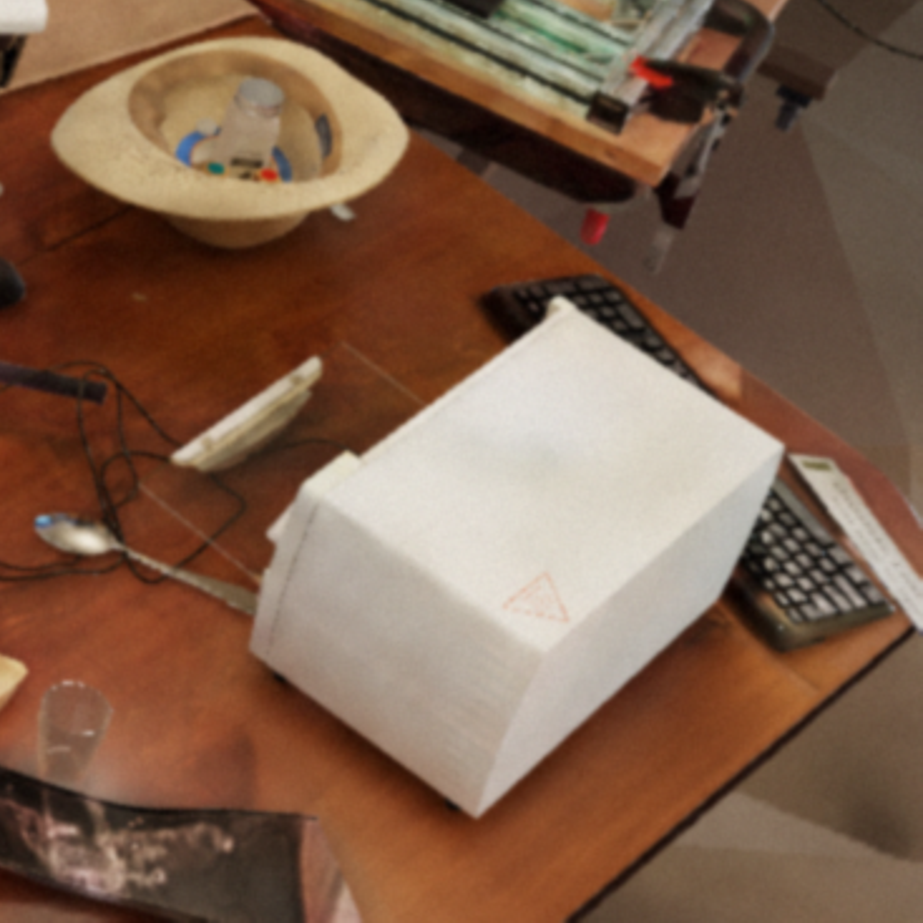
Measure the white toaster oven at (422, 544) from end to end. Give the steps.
True size ≈ 39.4 cm
Opposite edges: (276, 678), (637, 349)
Size in pixels = √((637 - 276)² + (678 - 349)²) = 488 px
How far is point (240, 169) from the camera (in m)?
2.695
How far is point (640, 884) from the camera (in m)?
3.299
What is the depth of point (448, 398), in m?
2.285
